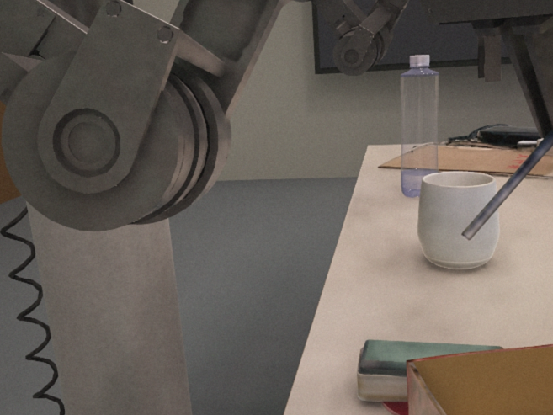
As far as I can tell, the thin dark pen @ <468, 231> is 450 millimetres from the camera.
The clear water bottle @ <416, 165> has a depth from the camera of 1035 millimetres.
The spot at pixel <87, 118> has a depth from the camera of 220 millimetres.
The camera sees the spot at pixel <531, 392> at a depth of 405 millimetres.
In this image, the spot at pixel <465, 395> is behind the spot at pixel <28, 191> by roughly 175 millimetres.
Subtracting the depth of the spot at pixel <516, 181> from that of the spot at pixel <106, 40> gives -239 millimetres.
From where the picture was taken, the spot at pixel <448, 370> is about 393 millimetres away.
